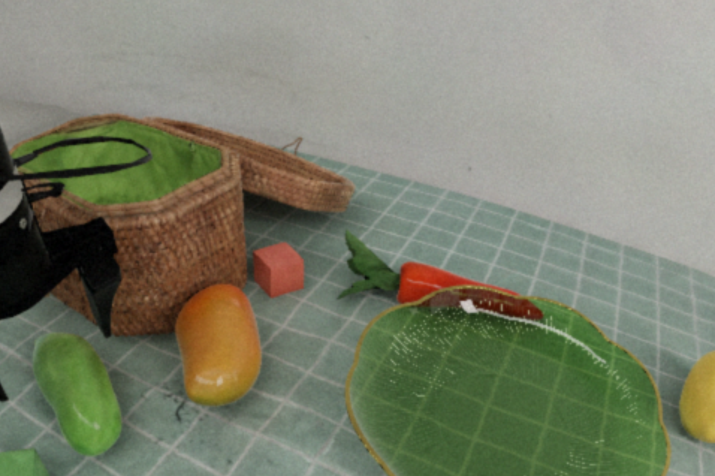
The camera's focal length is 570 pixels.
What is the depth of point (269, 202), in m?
0.675
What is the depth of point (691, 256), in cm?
58.3
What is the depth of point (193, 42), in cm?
78.6
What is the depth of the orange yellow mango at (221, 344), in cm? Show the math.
Actual size ≈ 6.1 cm
Edges: (179, 351), (260, 338)
Size in pixels = sqrt((260 - 179)^2 + (351 - 338)^2) = 82 px
Depth = focal length * actual size / size in pixels = 570 * 6.1 / 82 = 42.4 cm
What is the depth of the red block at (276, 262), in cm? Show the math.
Actual size ≈ 4.7 cm
Edges: (271, 245), (285, 293)
Size in pixels = sqrt((285 - 271)^2 + (293 - 245)^2) = 50 px
Depth = focal length * actual size / size in pixels = 570 * 4.7 / 50 = 53.6 cm
